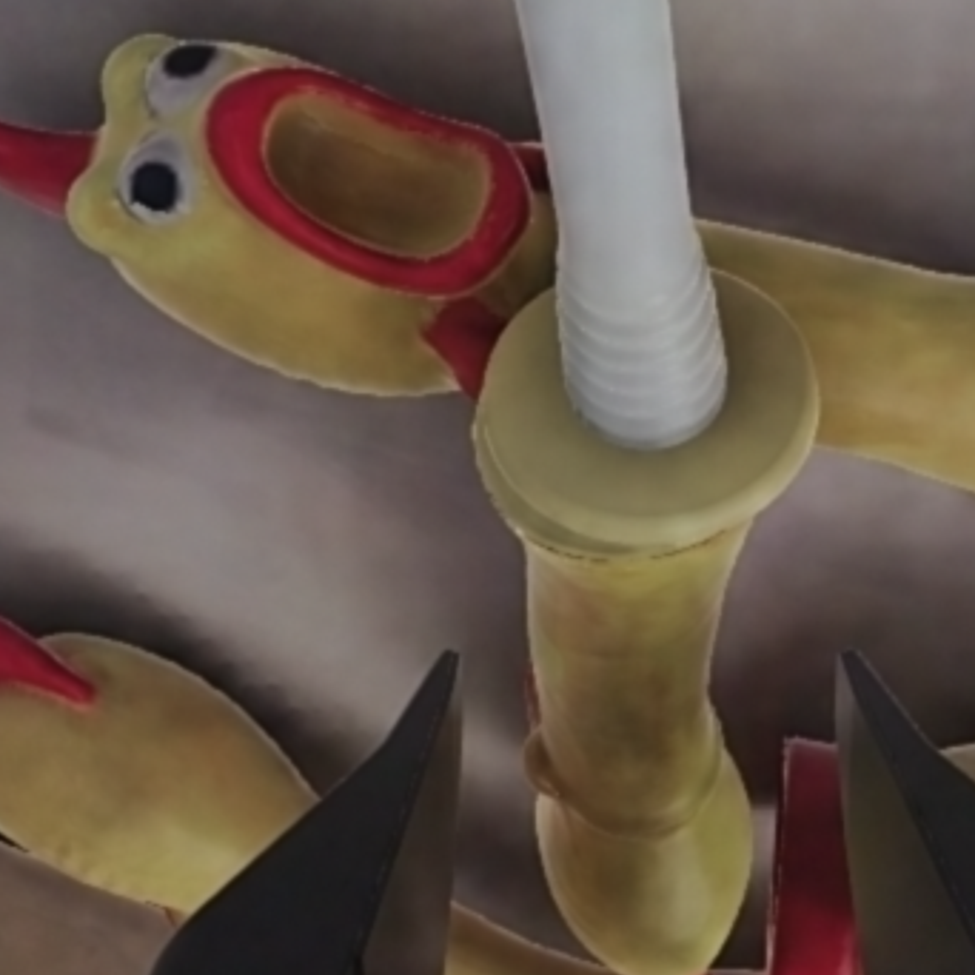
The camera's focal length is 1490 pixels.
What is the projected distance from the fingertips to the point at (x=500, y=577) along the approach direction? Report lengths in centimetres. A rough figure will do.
approximately 4 cm
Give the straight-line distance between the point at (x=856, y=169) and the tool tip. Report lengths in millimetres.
approximately 80 mm
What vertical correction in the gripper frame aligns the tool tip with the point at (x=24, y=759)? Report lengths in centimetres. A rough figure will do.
2 cm down
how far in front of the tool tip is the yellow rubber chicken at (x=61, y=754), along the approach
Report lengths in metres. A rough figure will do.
approximately 0.01 m
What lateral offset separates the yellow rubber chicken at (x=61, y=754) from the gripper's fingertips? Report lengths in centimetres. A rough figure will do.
9 cm to the left
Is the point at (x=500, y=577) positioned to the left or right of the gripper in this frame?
left
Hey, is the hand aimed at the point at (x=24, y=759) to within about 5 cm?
no
